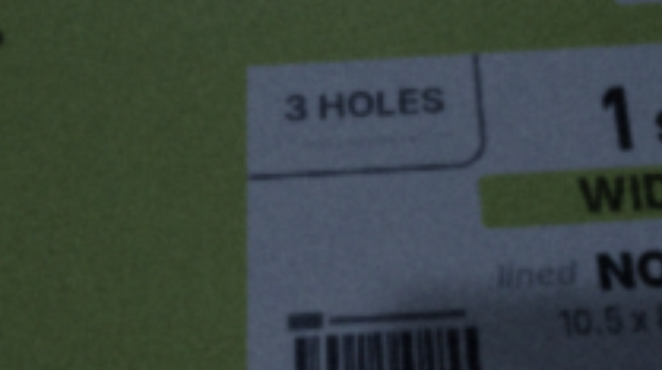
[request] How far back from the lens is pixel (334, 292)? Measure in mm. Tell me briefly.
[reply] The camera is separated from pixel (334, 292) by 189 millimeters.
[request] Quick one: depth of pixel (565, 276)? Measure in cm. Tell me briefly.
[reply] In this image, the depth of pixel (565, 276) is roughly 18.7 centimeters.
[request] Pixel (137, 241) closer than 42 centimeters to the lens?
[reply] Yes.
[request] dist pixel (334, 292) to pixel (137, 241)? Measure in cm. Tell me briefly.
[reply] The real-world distance between pixel (334, 292) and pixel (137, 241) is approximately 3.9 centimeters.
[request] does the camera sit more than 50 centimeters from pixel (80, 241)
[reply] No.
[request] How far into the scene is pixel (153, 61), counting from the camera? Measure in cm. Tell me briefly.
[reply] The camera sees pixel (153, 61) at a depth of 21.2 centimeters.
